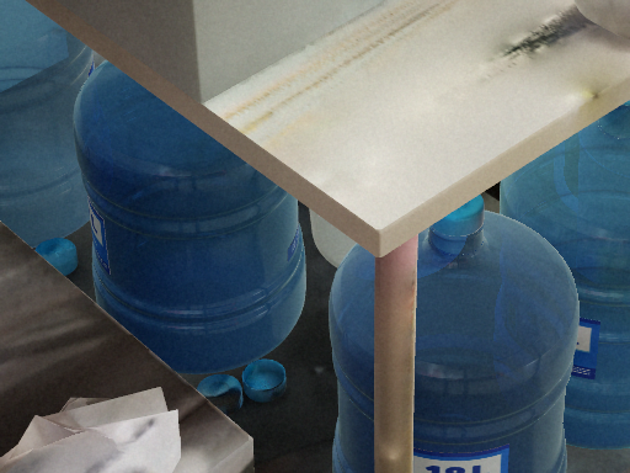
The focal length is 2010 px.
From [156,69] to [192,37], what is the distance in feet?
0.299

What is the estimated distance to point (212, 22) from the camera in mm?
1784

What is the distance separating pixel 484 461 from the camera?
2151mm

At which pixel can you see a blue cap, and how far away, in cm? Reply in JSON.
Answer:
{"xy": [267, 372], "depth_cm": 254.9}

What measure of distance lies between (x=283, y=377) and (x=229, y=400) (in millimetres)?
85

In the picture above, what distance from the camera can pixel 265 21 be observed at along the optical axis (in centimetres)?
183.3

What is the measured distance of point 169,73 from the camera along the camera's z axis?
72.71 inches

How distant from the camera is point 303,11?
1864 millimetres

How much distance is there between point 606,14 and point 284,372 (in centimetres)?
82.1

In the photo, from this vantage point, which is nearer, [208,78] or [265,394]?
[208,78]

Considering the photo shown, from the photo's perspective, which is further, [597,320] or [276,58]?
[597,320]

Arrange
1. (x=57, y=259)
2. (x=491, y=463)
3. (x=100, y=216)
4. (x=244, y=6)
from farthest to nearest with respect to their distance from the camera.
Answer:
(x=57, y=259), (x=100, y=216), (x=491, y=463), (x=244, y=6)

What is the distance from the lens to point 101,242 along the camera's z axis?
246.8cm

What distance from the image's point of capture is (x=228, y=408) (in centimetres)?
249.1

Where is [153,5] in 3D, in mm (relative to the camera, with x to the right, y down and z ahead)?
(-145, -207, 1809)

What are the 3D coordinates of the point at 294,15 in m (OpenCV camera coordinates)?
(-0.019, -0.204, 1.858)

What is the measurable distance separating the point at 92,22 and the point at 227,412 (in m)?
0.722

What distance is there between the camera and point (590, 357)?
2322 mm
